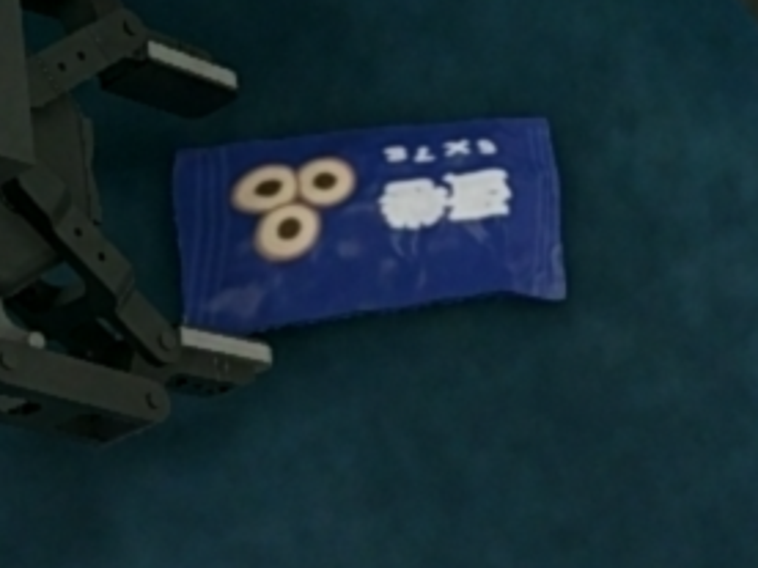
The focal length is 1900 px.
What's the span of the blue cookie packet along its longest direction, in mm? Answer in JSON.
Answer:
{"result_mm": 123}
